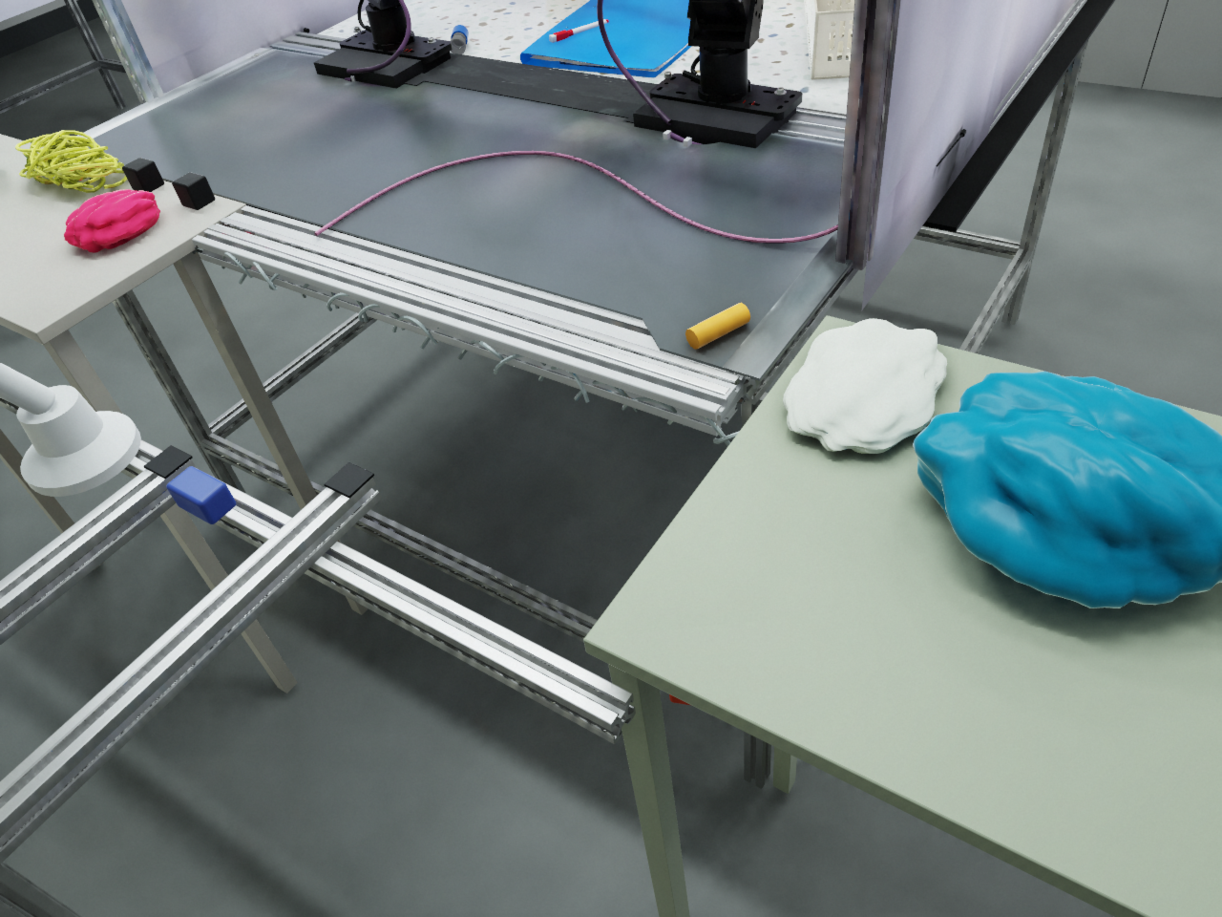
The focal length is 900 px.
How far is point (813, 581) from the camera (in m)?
0.641
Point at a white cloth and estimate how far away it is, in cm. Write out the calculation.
Pixel: (843, 377)
Edges: (798, 372), (934, 402)
Size in the image = √((934 - 798)² + (402 - 372)²) = 139 px
Physical size ≈ 11.4 cm
Depth = focal length · physical size / size in the image = 900 · 11.4 / 139 = 73.8 cm
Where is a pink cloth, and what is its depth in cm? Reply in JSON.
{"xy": [103, 219], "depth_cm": 109.5}
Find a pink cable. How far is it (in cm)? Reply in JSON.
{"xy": [538, 153], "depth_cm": 116.8}
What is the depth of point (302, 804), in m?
1.406
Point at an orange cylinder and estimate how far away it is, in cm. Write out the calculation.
Pixel: (723, 326)
Edges: (687, 341), (748, 310)
Size in the image = √((748 - 687)² + (341 - 310)²) = 68 px
Physical size ≈ 6.5 cm
Depth = focal length · physical size / size in the image = 900 · 6.5 / 68 = 86.0 cm
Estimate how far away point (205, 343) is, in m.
2.361
